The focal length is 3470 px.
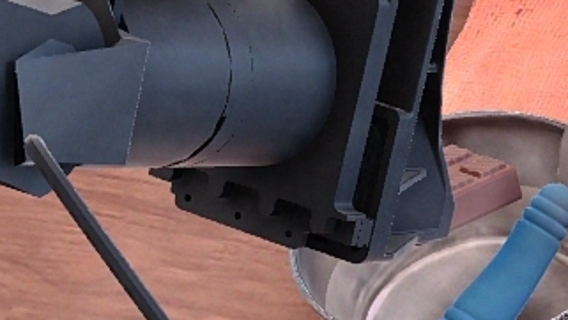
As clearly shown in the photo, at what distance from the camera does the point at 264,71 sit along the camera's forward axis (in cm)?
102.9

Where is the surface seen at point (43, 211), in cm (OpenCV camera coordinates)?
(-8.9, 1.9, 129.0)

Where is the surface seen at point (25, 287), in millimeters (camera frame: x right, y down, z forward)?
(-94, 46, 1260)

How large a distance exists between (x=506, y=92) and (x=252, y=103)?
0.872 feet

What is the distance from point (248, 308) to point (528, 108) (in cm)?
12.9

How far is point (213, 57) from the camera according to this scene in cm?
100.8

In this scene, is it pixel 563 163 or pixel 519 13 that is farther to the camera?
pixel 519 13

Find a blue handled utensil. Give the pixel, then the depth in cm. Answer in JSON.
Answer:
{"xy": [515, 260], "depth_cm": 118.5}

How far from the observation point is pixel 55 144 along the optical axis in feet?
3.051

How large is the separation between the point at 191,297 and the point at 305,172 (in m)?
0.182

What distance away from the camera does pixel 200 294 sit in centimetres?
124.0

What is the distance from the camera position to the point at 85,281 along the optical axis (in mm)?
1256

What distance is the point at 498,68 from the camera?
128.8 cm

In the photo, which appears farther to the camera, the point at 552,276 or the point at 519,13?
the point at 519,13

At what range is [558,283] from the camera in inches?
47.56

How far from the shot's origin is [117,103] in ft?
3.116

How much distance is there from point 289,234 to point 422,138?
2.58 inches
